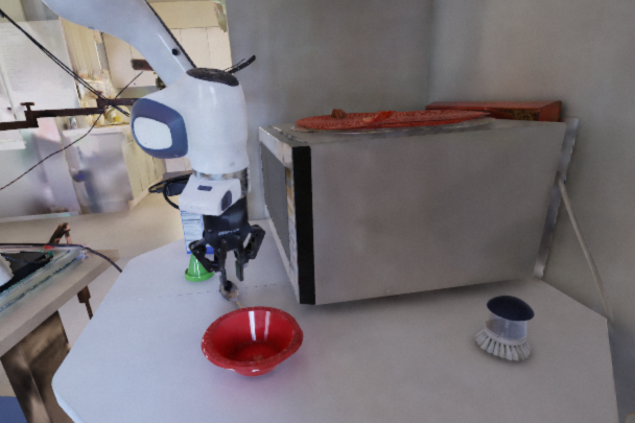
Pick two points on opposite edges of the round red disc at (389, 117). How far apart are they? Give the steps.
Actual size ≈ 39.0 cm
Edges: (297, 125), (473, 111)
Size in pixels = sqrt((473 - 297)^2 + (125 - 111)^2) = 177 px
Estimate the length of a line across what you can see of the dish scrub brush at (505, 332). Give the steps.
Actual size ≈ 5.8 cm
Edges: (500, 356), (509, 319)
Size in pixels = sqrt((509 - 500)^2 + (356 - 319)^2) = 38 px
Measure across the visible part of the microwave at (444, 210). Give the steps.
Actual size ≈ 57.3 cm
Edges: (265, 214), (547, 209)
Size in pixels = sqrt((547 - 265)^2 + (214 - 209)^2) = 282 px
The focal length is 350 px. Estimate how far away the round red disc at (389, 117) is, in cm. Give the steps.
Distance = focal length * actual size / size in pixels = 350 * 39.0 / 177 = 77.1 cm
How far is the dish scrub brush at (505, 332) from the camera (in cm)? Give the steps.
Distance = focal length * actual size / size in pixels = 350 * 5.8 / 38 = 53.4 cm
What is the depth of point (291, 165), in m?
0.538
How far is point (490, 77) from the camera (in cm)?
80.6
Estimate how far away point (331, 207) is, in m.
0.568
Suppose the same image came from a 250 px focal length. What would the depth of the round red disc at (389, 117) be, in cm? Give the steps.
Distance = focal length * actual size / size in pixels = 250 * 39.0 / 177 = 55.1 cm
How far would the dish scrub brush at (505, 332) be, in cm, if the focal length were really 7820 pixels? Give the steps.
Distance = focal length * actual size / size in pixels = 7820 * 5.8 / 38 = 1193.6 cm
